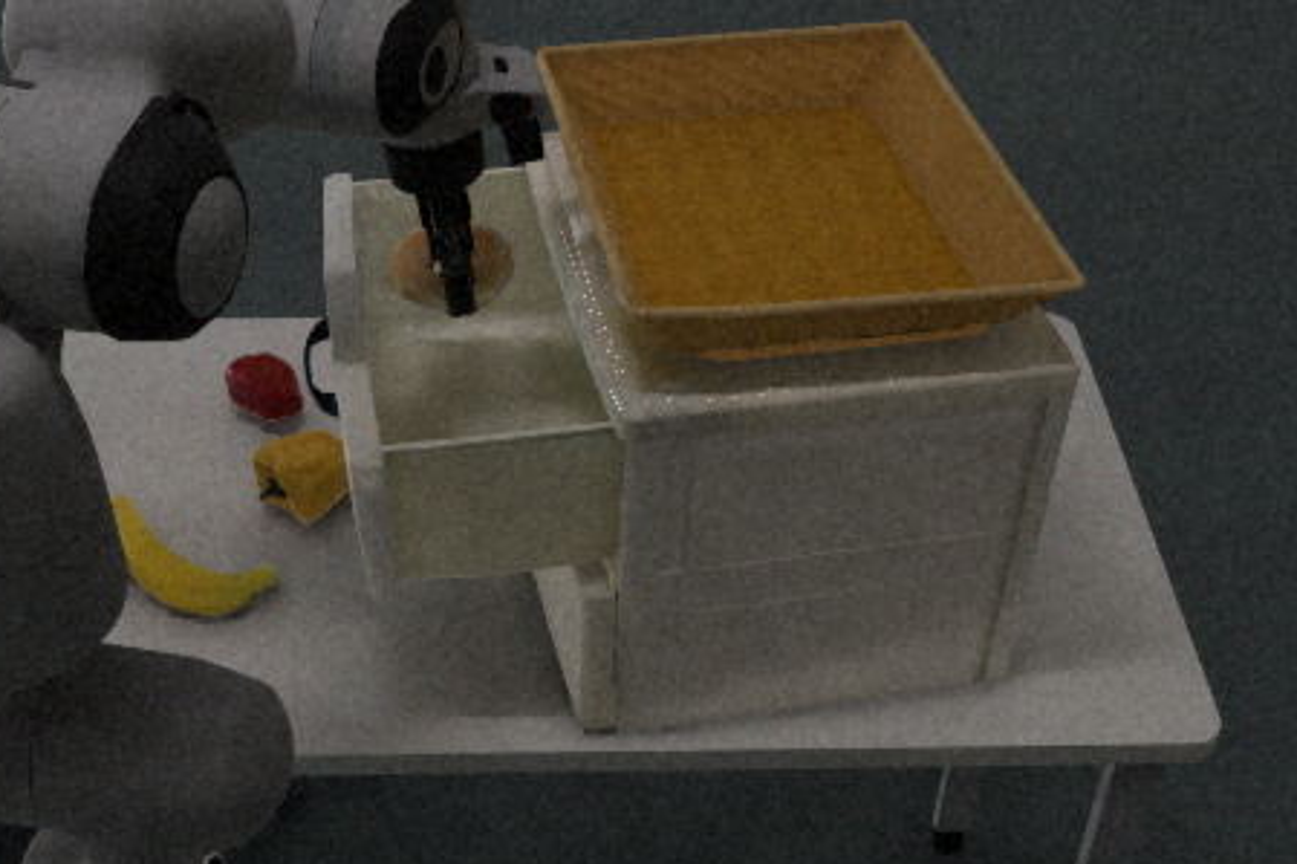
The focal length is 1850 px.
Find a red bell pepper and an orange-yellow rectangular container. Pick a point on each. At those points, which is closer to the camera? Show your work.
Red bell pepper: pixel (281, 394), depth ≈ 177.5 cm
Orange-yellow rectangular container: pixel (876, 238), depth ≈ 145.4 cm
Comparison: 145.4 < 177.5
Closer: orange-yellow rectangular container
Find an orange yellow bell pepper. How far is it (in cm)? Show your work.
Position in the image: (290, 466)
Edges: (294, 436), (311, 522)
Size in the image = √((311 - 294)² + (522 - 436)²) = 88 px
Physical size ≈ 8.2 cm
Depth = focal length · physical size / size in the image = 1850 · 8.2 / 88 = 172.4 cm
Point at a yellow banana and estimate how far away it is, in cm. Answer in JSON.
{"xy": [215, 593], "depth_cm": 159.9}
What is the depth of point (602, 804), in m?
2.425
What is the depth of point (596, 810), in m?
2.418
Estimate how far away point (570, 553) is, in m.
1.418
